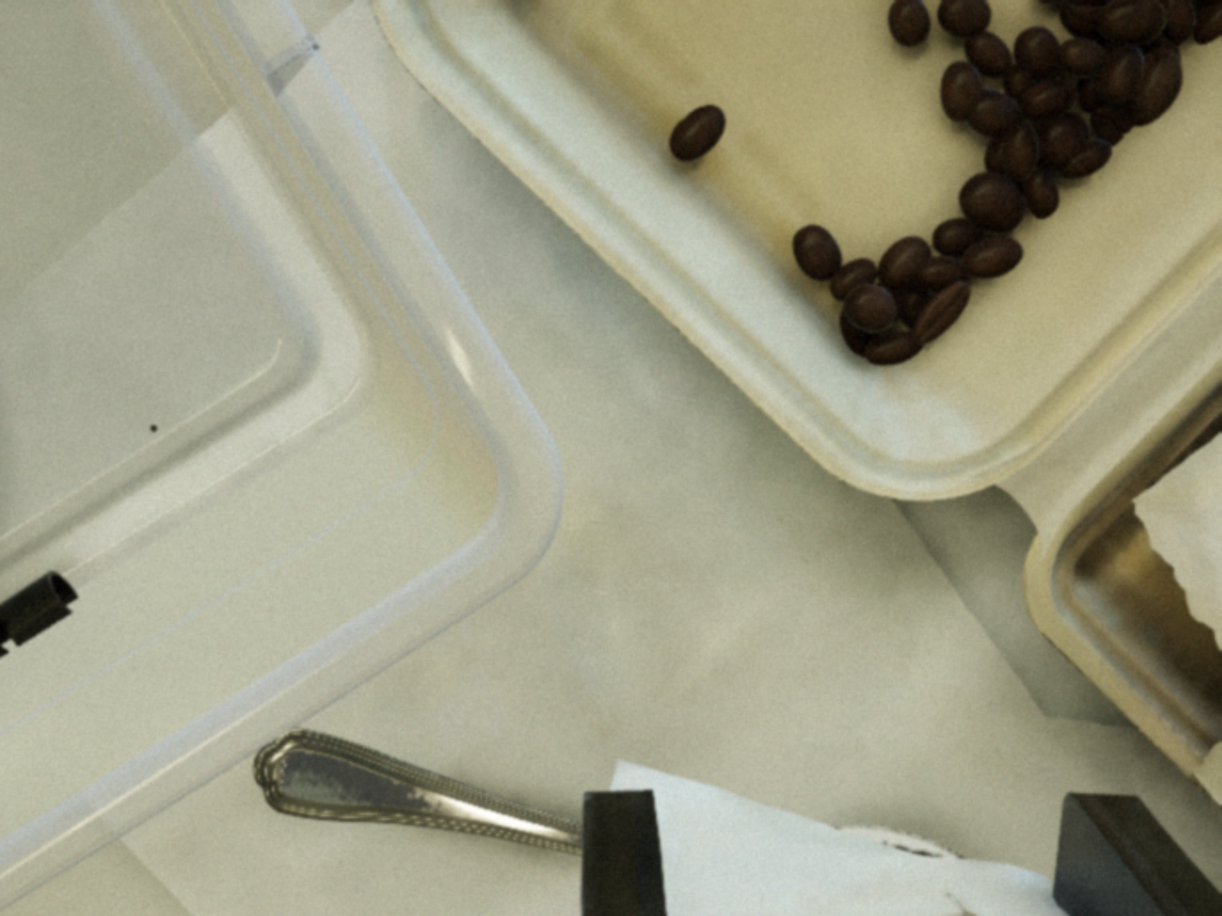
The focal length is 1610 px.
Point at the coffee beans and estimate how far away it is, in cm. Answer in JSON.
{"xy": [959, 237], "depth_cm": 31.7}
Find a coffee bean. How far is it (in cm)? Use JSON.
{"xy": [691, 128], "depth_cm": 30.8}
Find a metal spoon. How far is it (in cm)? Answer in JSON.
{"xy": [385, 792], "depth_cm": 34.8}
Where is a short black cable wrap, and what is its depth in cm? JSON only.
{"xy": [27, 610], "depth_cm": 32.4}
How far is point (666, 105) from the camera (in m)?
0.309
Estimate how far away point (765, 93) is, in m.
0.310
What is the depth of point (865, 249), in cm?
32.0
